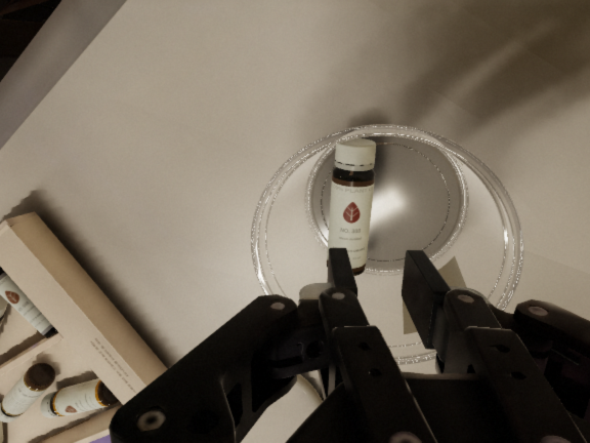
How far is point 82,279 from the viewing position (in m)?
0.314

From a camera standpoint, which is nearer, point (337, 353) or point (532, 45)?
point (337, 353)

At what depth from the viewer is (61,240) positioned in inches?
12.56

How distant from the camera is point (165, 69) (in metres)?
0.248

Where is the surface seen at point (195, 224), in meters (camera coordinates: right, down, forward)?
(-0.070, 0.002, 0.285)

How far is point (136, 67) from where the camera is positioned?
0.252 meters

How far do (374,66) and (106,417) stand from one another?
14.33 inches

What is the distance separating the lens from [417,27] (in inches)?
8.24

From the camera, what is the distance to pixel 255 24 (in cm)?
22.7

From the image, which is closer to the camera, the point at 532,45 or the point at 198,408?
the point at 198,408

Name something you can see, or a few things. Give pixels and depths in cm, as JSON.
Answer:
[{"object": "white bottle", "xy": [353, 208], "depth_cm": 22.5}]

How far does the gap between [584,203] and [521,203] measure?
1.20 inches

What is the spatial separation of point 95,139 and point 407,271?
227 mm

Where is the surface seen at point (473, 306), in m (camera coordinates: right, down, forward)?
(0.052, 0.024, 0.118)

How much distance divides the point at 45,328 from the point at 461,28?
13.76 inches

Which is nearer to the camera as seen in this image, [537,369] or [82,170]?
[537,369]

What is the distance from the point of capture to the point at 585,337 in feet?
0.343

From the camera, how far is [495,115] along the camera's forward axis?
216 mm
